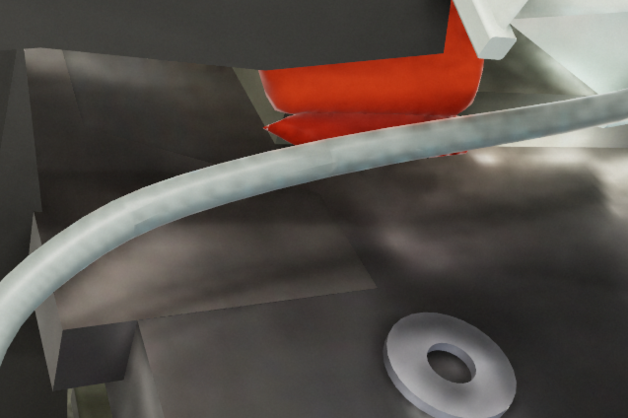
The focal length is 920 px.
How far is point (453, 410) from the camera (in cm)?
13.6
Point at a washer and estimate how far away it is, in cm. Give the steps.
Position in the image: (493, 388)
Opposite edges: (387, 336), (511, 402)
Span in the image = sqrt((511 - 387)**2 + (402 - 336)**2) = 140 px
Real span ~ 2.1 cm
Distance = focal length * real span / span in the image = 920 * 2.1 / 140 = 13.8 cm
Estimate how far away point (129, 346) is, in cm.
14.3
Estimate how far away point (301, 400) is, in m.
0.134
